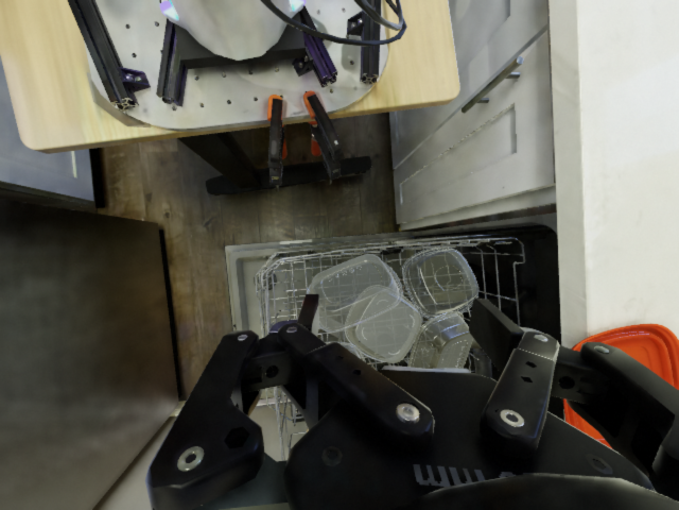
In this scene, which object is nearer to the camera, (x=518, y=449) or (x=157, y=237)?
(x=518, y=449)

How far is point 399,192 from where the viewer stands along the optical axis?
1057 millimetres

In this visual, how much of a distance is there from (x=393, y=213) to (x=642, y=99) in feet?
3.015

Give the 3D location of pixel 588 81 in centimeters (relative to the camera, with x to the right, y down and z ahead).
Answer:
(30.4, -21.2, 33.0)

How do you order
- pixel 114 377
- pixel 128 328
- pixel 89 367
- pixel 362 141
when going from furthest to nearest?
pixel 362 141 > pixel 128 328 > pixel 114 377 > pixel 89 367

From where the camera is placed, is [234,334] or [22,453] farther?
[22,453]

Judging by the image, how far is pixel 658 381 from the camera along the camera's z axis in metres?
0.085

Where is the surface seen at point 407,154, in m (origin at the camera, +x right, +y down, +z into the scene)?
(0.239, -0.349, 0.940)

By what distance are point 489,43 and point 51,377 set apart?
113.0cm

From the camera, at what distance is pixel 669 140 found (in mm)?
345

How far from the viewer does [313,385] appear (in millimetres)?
90

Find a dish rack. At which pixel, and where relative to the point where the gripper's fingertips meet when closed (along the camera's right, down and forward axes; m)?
(473, 243), offset (0.258, -0.053, 0.414)

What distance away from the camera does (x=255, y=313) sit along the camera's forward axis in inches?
40.46

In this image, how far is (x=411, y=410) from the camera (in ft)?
0.221

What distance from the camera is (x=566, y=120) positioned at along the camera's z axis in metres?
0.350

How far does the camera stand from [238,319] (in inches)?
38.90

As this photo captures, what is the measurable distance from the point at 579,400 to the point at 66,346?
0.916 m

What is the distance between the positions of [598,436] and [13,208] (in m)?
1.059

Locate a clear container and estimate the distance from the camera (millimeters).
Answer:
(395, 326), 609 millimeters
